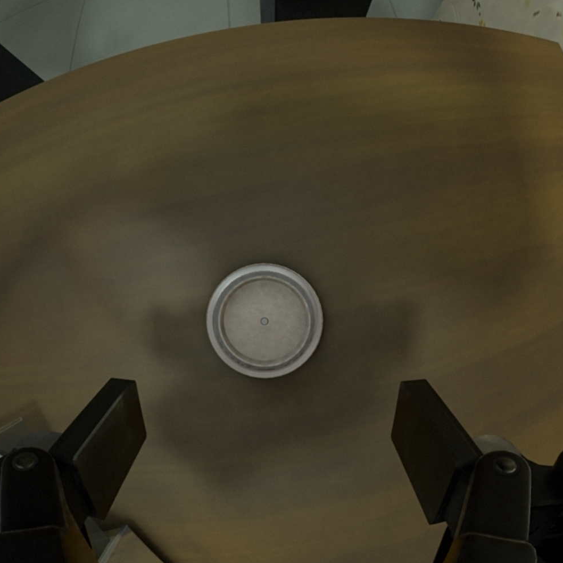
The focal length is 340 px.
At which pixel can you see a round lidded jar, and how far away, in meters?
(272, 306), 0.173 meters

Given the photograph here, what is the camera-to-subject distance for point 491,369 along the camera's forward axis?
19.7cm

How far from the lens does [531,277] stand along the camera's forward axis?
7.70 inches

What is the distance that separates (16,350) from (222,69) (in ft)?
0.788

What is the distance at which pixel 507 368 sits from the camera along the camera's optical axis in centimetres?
19.7

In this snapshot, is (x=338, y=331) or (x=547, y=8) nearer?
(x=338, y=331)

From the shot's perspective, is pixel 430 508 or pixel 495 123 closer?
pixel 430 508

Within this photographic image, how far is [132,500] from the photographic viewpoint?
0.636 ft

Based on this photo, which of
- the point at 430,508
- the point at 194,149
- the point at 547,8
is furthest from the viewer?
the point at 547,8

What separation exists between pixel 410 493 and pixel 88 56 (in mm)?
1403

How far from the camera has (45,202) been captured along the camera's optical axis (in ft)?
0.605

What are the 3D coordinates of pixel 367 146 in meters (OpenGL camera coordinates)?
(0.052, 0.081, -0.189)

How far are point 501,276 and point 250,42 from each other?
0.748 ft

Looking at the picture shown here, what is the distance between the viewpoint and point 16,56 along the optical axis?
867 millimetres

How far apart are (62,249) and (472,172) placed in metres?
0.272

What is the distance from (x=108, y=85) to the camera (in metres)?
0.182

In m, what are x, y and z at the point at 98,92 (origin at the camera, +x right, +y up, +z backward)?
(-0.125, 0.126, -0.182)

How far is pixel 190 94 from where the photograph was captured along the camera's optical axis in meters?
0.185
